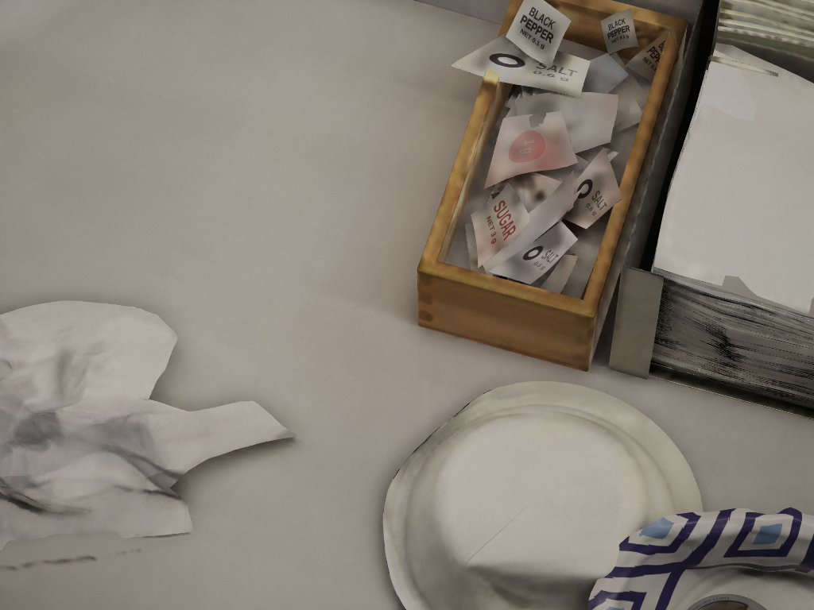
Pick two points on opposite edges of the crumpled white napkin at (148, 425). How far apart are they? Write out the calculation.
True span ≈ 11.2 cm
Edges: (148, 312), (148, 536)
Apparent span = 536 - 312 = 224 px
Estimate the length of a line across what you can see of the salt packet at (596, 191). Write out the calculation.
True span ≈ 3.3 cm
Edges: (572, 222), (613, 171)
Apparent span = √((613 - 572)² + (222 - 171)²) = 65 px
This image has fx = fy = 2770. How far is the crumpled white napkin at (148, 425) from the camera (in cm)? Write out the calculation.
Distance from the camera = focal length · true span / apparent span = 2770 · 11.2 / 224 = 138.5 cm
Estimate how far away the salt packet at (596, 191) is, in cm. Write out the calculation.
Distance from the camera = focal length · true span / apparent span = 2770 · 3.3 / 65 = 140.6 cm
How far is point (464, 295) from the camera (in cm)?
134.8
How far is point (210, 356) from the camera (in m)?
1.389
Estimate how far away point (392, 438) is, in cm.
136.7
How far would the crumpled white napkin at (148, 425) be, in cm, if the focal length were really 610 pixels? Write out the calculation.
Distance from the camera = focal length · true span / apparent span = 610 · 11.2 / 224 = 30.5 cm
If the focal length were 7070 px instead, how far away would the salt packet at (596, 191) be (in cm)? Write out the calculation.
Distance from the camera = focal length · true span / apparent span = 7070 · 3.3 / 65 = 358.9 cm
